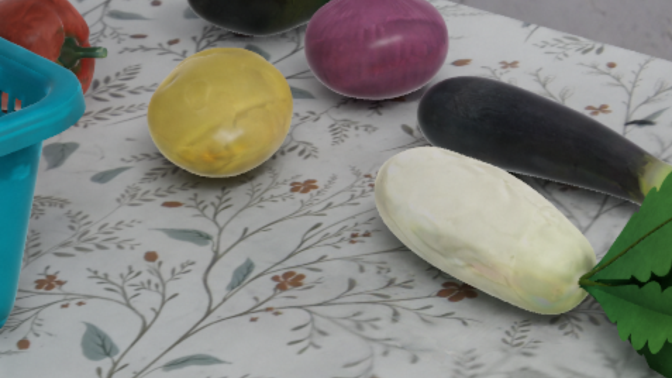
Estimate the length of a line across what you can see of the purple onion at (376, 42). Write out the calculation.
True span ≈ 7.1 cm
Edges: (325, 84), (428, 1)
Apparent span = √((428 - 325)² + (84 - 1)²) = 132 px
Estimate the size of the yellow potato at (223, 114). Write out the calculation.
True span ≈ 6.5 cm
Edges: (176, 67), (268, 159)
Apparent span = √((268 - 176)² + (159 - 67)²) = 130 px
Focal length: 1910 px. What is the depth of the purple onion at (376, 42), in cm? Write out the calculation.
Distance = focal length · true span / apparent span = 1910 · 7.1 / 132 = 102.7 cm
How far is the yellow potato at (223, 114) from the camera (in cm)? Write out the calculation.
Distance = focal length · true span / apparent span = 1910 · 6.5 / 130 = 95.5 cm
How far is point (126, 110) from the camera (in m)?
1.01
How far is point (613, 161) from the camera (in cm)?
88.9
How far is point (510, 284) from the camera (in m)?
0.80
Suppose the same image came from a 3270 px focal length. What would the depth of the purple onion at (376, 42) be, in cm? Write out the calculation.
Distance = focal length · true span / apparent span = 3270 · 7.1 / 132 = 175.9 cm
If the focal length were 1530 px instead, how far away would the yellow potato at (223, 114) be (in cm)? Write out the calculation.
Distance = focal length · true span / apparent span = 1530 · 6.5 / 130 = 76.5 cm
